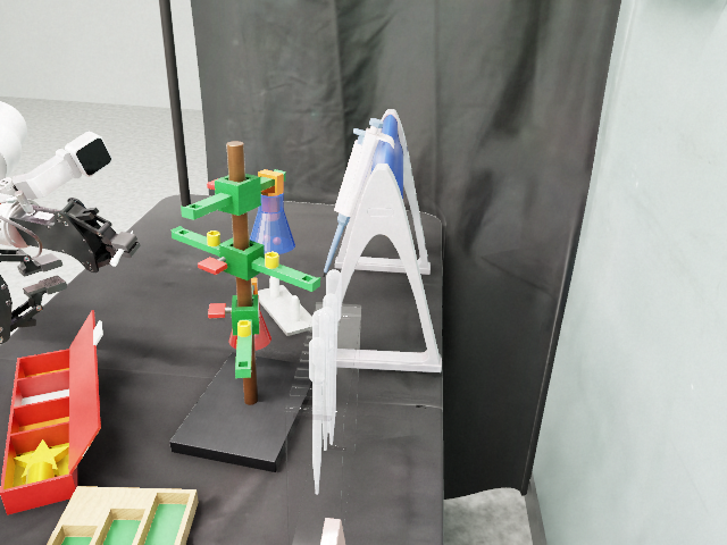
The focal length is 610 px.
[request] Please tell me the depth of the red box @ (53, 392) as seen from the camera.
[reply] 73.7 centimeters.
[request] How far back from the lens is pixel (134, 419)?
[reply] 70.6 centimeters.
[request] Where along the depth axis is the green block @ (242, 328), counting from the camera?
[reply] 60.9 centimeters.
[request] State how much farther from the camera pixel (157, 224) is than pixel (24, 217).
[reply] 52.7 centimeters.
[request] How far is pixel (382, 502) from me, looking through this camera?
[reply] 61.5 centimeters.
